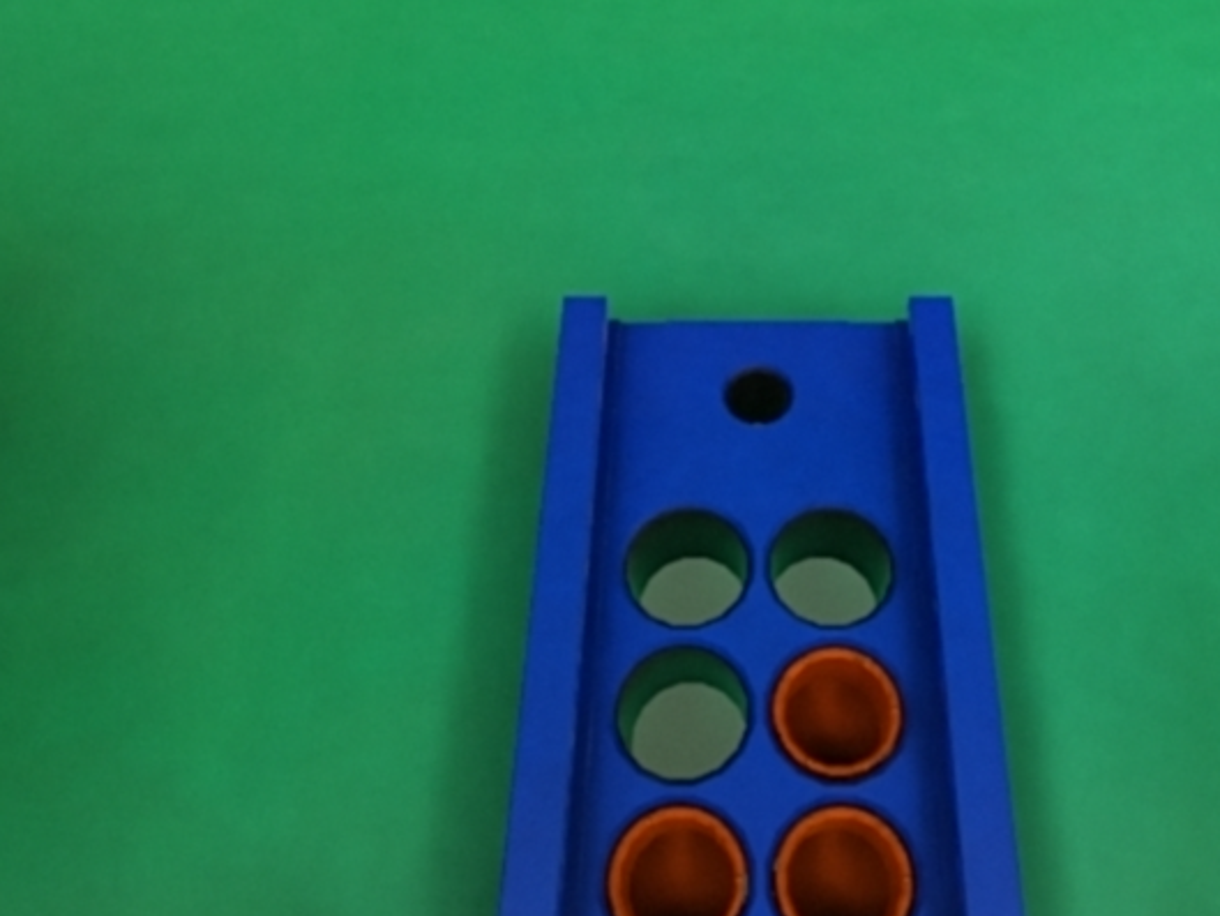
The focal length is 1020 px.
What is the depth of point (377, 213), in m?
0.210
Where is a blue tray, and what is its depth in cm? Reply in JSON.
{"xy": [716, 566], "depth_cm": 16.9}
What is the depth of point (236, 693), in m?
0.163
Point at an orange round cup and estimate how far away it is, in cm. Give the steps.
Position in the image: (697, 868)
Edges: (609, 881), (744, 881)
Apparent span = 744 − 609 = 135 px
Physical span ≈ 1.7 cm
Distance = focal length × physical span ÷ apparent span = 1020 × 1.7 ÷ 135 = 12.8 cm
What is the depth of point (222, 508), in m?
0.178
